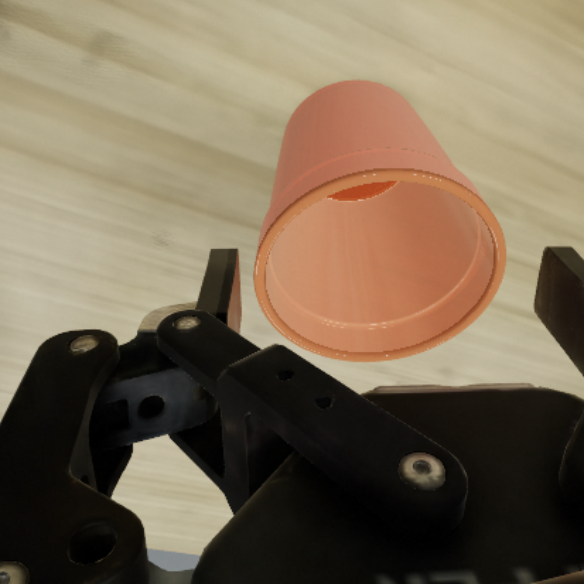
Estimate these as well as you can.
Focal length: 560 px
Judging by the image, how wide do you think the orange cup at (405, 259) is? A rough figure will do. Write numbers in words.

seven centimetres

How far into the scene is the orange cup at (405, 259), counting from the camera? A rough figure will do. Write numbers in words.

twenty-two centimetres

